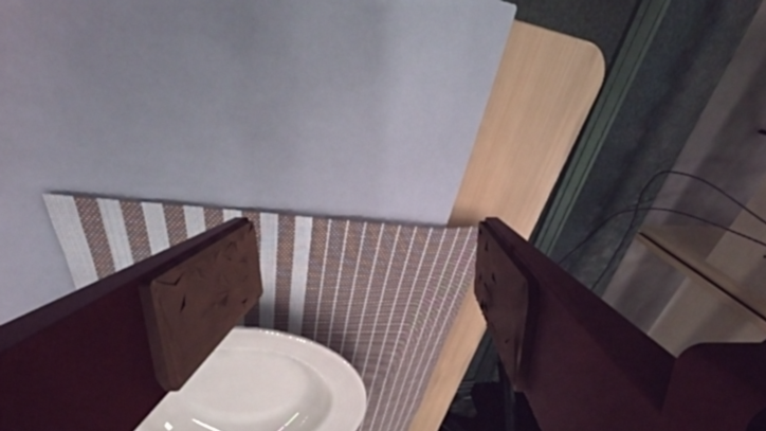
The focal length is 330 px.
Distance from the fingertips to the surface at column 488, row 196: 0.207 m.
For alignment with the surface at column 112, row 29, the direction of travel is left.
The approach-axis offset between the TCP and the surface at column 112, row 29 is 0.096 m.
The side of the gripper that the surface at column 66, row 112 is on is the left.
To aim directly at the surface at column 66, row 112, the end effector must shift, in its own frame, up.
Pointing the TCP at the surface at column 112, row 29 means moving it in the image up.
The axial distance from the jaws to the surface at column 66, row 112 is 0.099 m.
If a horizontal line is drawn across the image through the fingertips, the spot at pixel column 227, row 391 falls below it.
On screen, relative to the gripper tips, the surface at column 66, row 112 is higher.
